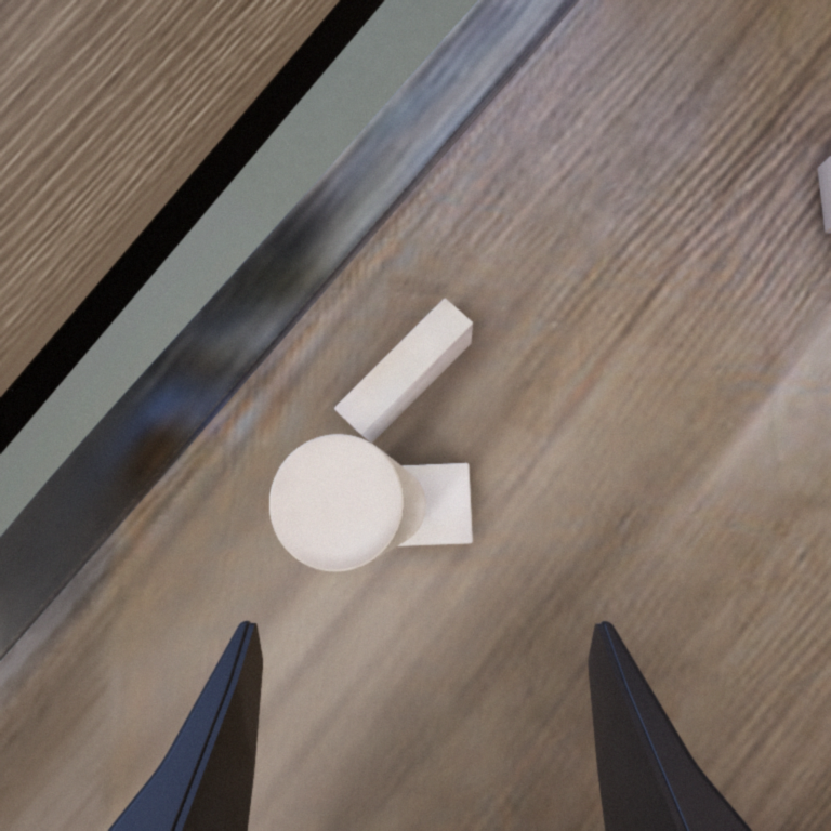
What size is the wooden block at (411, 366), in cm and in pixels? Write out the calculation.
Actual size ≈ 6.0 cm
Edge pixels: (352, 426), (464, 314)
Size in the image = √((464 - 352)² + (426 - 314)²) = 158 px
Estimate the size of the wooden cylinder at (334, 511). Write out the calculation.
Actual size ≈ 3.0 cm
Edge pixels: (291, 555), (390, 456)
Size in the image = √((390 - 291)² + (555 - 456)²) = 140 px
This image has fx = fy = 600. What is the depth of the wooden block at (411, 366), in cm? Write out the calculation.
Depth = focal length · actual size / size in the image = 600 · 6.0 / 158 = 22.8 cm
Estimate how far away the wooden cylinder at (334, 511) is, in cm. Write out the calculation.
Depth = focal length · actual size / size in the image = 600 · 3.0 / 140 = 12.9 cm
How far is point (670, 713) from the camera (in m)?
0.23
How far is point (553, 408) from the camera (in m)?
0.25
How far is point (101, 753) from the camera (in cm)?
24.2
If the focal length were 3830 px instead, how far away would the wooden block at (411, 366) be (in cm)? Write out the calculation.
Depth = focal length · actual size / size in the image = 3830 · 6.0 / 158 = 145.4 cm
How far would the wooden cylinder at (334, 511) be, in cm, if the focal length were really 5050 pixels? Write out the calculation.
Depth = focal length · actual size / size in the image = 5050 · 3.0 / 140 = 108.2 cm
